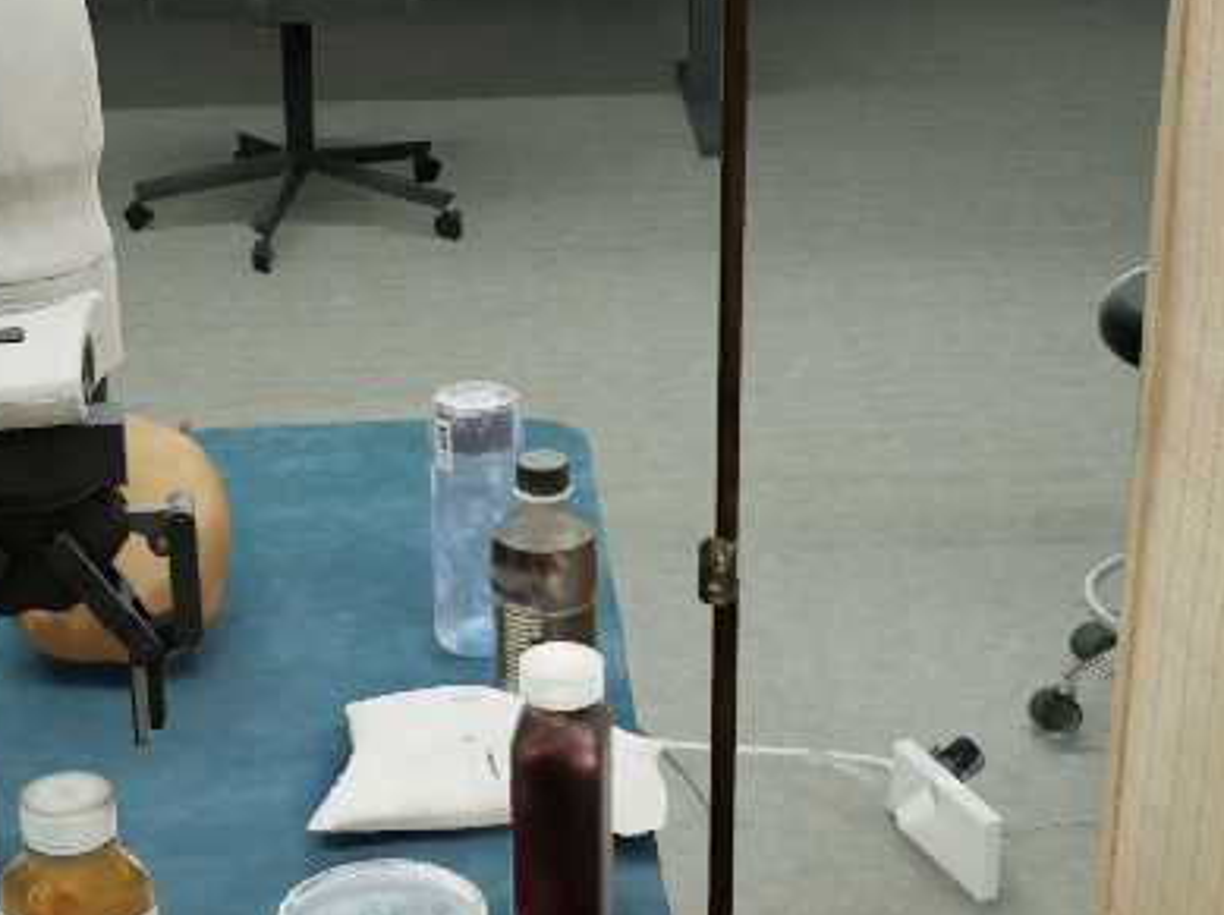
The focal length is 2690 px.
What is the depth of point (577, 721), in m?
1.294
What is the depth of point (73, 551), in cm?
108.1
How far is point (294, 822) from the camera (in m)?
1.487
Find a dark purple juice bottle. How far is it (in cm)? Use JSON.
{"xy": [567, 910], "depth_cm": 132.2}
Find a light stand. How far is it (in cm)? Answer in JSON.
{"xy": [715, 573], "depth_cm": 168.6}
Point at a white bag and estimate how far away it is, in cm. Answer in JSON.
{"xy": [438, 778], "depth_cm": 146.1}
